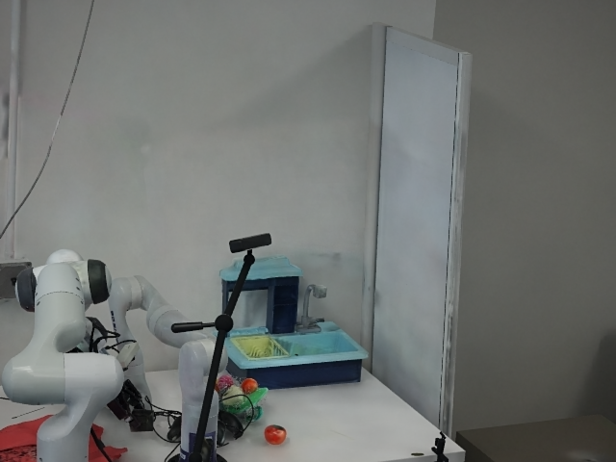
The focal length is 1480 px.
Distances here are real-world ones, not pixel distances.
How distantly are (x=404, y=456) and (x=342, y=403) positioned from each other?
1.242 ft

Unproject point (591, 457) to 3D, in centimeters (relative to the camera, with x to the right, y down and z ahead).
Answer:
(87.7, 70.1, 456.2)

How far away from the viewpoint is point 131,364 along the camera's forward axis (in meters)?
4.020

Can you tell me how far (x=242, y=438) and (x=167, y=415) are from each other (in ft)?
0.750

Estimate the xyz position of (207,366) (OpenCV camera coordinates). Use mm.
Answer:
(-250, 336, 3662)

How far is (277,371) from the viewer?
14.185 ft

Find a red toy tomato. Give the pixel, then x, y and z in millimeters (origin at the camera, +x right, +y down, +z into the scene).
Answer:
(270, 434), at (-99, 545, 3950)

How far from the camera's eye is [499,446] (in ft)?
15.085

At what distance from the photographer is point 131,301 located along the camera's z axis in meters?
3.987

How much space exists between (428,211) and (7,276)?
1207 millimetres

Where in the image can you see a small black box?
(141,416)

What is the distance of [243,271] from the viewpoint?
11.452 ft

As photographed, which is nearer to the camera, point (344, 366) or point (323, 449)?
point (323, 449)

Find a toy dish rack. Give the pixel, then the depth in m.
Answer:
[249, 348], 4.452 m

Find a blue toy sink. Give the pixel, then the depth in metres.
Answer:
(330, 354), 4.358 metres

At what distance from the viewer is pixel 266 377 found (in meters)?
4.320

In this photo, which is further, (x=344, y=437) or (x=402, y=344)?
(x=402, y=344)

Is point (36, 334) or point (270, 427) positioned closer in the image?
point (36, 334)

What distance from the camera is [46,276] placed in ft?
10.749

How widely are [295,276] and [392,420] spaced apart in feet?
1.854

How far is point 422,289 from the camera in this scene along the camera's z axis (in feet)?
14.201
